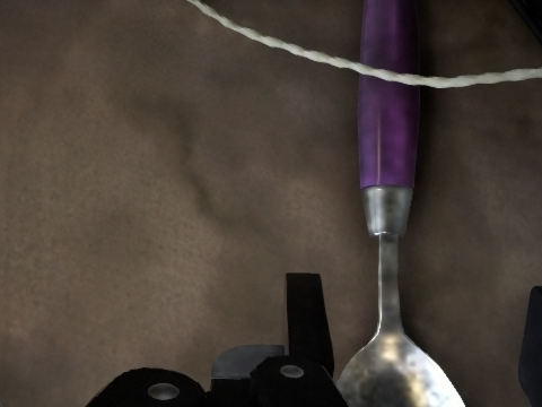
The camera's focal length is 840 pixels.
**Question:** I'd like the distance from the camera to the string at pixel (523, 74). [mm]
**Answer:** About 173 mm

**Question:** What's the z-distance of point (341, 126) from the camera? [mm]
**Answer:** About 215 mm

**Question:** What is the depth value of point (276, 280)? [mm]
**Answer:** About 206 mm

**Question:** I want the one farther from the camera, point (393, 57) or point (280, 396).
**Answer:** Point (393, 57)

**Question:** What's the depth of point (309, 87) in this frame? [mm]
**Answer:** About 217 mm

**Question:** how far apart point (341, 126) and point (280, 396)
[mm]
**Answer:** About 112 mm

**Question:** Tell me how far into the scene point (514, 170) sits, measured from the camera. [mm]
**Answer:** About 214 mm

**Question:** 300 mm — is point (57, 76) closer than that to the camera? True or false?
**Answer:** True

